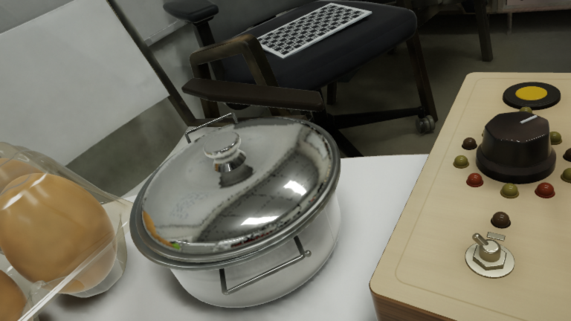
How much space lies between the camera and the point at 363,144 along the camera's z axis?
147.9cm

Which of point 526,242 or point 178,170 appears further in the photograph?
point 178,170

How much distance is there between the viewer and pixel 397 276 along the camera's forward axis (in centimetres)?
12.8

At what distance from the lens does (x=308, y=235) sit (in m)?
0.157

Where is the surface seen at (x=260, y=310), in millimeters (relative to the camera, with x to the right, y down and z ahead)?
(-11, 64, 165)

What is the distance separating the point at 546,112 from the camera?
0.565 feet

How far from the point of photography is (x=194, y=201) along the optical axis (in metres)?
0.154

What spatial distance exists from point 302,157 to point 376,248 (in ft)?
0.180

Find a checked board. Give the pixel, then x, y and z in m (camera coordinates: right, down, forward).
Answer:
(323, 16), at (0.111, -0.425, 1.155)

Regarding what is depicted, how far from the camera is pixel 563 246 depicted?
0.121m

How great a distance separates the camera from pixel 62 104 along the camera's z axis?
909 millimetres

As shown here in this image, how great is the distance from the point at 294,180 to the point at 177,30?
1243 millimetres

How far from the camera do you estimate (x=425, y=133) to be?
143.2cm

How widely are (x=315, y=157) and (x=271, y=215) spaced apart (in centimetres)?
3.4

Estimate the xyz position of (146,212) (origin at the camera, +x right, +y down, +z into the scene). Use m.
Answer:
(-0.058, 0.022, 0.165)

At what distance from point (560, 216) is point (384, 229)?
71 millimetres

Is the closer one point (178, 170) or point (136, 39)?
point (178, 170)

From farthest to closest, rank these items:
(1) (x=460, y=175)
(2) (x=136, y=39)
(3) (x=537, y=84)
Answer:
(2) (x=136, y=39)
(3) (x=537, y=84)
(1) (x=460, y=175)
